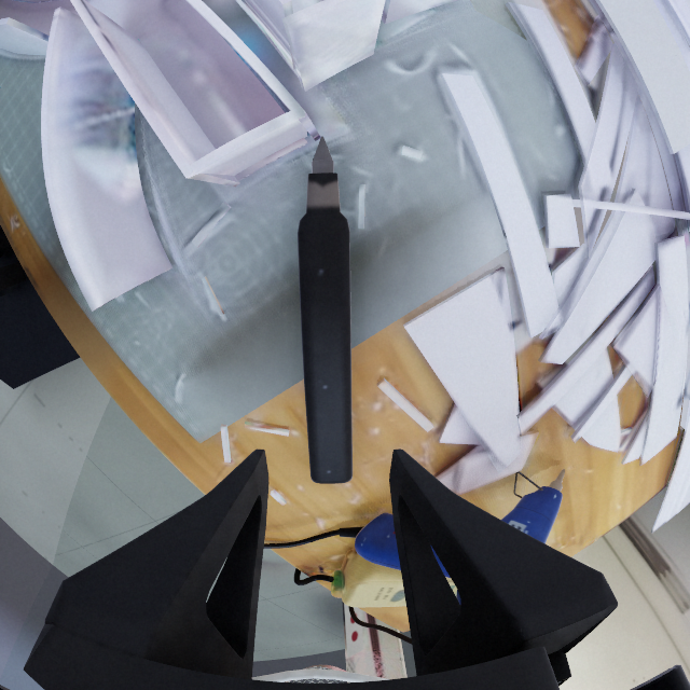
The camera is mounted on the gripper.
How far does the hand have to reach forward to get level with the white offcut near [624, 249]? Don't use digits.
Six centimetres.
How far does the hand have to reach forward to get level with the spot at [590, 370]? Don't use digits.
Seven centimetres.
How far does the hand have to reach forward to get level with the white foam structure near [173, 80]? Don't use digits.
Seven centimetres.
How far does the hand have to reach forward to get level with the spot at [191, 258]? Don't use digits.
Seven centimetres.
